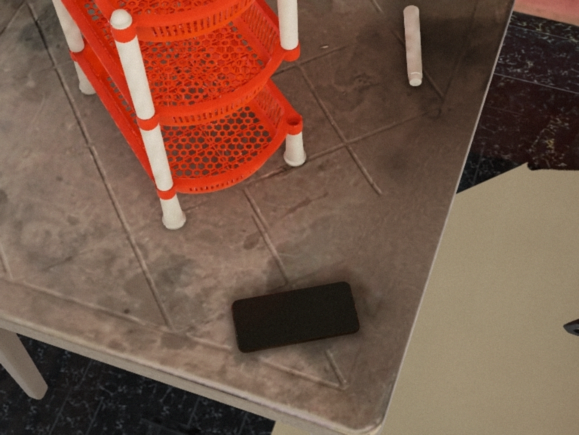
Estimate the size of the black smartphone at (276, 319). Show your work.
True size ≈ 16.3 cm
Opposite edges: (234, 327), (355, 306)
Size in the image = √((355 − 234)² + (327 − 306)²) = 123 px
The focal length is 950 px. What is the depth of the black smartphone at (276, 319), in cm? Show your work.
Depth = focal length × true size / size in the image = 950 × 16.3 / 123 = 125.9 cm
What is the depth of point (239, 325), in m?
1.25
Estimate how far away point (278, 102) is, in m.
1.33
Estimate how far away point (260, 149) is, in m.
1.36
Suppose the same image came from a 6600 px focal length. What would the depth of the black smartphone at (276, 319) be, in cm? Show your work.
Depth = focal length × true size / size in the image = 6600 × 16.3 / 123 = 874.6 cm
